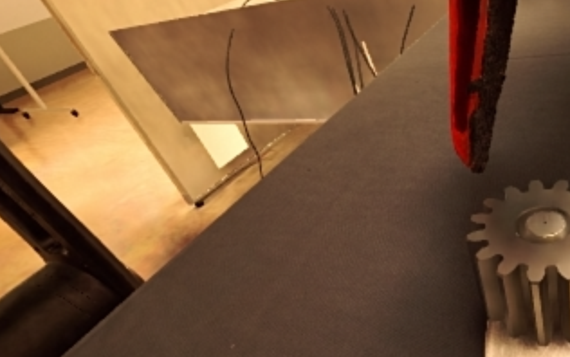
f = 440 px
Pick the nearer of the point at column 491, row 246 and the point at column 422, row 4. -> The point at column 491, row 246 is nearer the lens.
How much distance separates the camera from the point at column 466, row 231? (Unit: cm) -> 16.0 cm.
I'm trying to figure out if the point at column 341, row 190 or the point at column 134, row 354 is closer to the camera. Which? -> Pretty sure it's the point at column 134, row 354.
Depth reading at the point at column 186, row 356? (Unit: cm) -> 17.3 cm.
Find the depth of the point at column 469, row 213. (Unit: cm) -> Around 16.8 cm.
